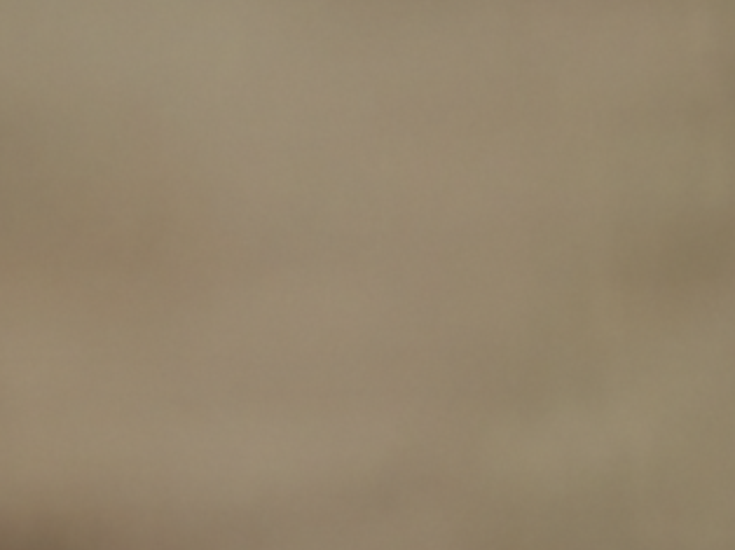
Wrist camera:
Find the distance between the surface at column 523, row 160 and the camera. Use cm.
6.5 centimeters
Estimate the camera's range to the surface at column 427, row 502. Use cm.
6.7 centimeters
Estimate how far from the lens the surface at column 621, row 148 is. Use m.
0.064 meters
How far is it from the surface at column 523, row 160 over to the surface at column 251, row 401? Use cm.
1.4 centimeters
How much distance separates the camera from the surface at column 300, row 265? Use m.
0.066 meters
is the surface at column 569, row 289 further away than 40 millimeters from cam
Yes
